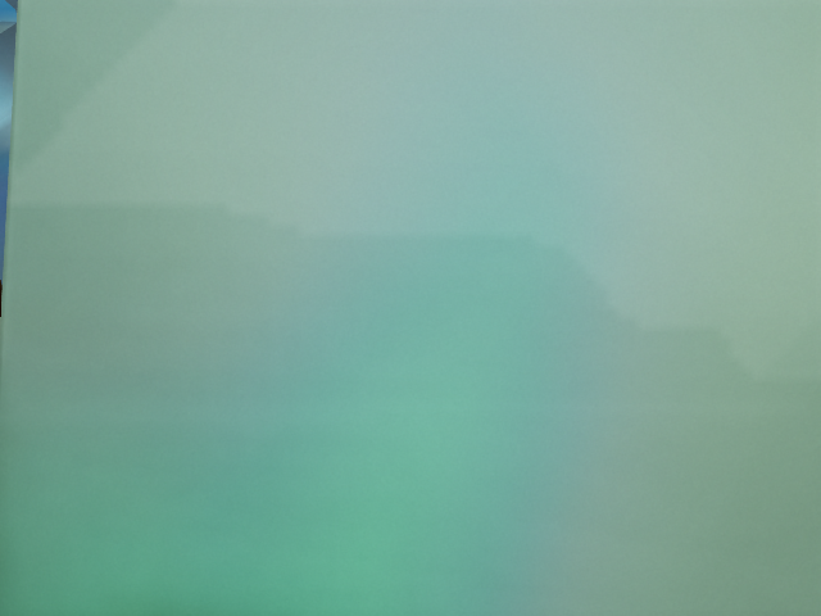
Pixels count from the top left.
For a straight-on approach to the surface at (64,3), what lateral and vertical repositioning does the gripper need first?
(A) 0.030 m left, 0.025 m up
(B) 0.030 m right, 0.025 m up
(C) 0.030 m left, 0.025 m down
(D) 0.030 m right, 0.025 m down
A
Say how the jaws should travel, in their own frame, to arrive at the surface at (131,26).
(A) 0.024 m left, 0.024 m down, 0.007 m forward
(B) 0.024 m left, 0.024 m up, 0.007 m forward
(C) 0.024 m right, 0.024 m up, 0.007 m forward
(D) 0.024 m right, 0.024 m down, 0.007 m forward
B
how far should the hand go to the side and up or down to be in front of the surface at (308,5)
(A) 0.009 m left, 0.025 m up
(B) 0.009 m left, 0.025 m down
A
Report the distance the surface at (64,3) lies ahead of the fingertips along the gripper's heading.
0.009 m
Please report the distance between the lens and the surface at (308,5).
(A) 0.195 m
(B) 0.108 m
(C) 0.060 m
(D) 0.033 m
C
